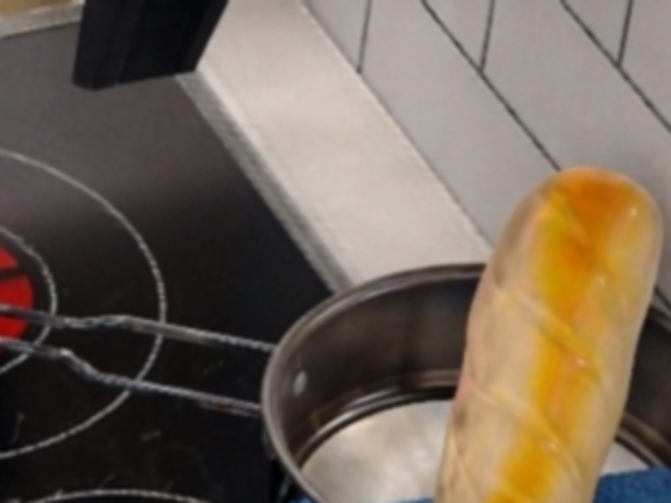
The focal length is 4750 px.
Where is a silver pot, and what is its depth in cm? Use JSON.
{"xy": [406, 345], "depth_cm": 97.7}
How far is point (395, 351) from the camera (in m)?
0.977
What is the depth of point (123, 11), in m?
0.933
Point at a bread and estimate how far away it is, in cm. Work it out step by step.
Location: (537, 301)
Edge pixels: (465, 350), (627, 389)
Apparent span = √((627 - 465)² + (389 - 350)²) = 167 px
True span ≈ 3.3 cm
Distance from the camera = focal length × true span / apparent span = 4750 × 3.3 / 167 = 93.9 cm
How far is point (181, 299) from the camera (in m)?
1.007
